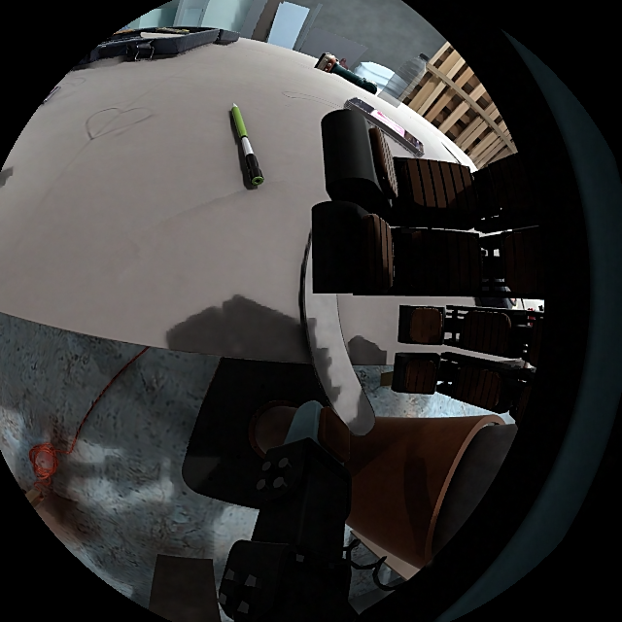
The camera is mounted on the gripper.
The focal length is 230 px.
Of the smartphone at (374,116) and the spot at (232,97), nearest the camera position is the spot at (232,97).
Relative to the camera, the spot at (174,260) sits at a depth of 107mm.
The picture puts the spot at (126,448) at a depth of 582mm.
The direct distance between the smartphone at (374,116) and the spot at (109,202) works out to 398mm.
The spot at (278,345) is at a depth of 116mm.
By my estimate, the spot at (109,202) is 97mm from the camera.
